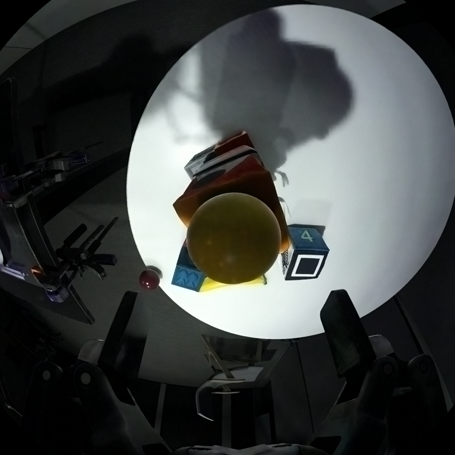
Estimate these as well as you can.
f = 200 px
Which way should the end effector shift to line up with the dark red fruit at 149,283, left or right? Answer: Left
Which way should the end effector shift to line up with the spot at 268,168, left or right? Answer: Right
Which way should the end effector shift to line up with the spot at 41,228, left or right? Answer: Left
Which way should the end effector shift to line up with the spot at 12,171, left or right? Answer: Left
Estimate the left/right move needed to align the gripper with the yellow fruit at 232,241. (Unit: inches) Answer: Left: 0.1 inches
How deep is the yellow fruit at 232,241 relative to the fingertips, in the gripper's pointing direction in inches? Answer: Roughly 0.7 inches
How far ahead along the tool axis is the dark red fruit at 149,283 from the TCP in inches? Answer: Roughly 9.2 inches
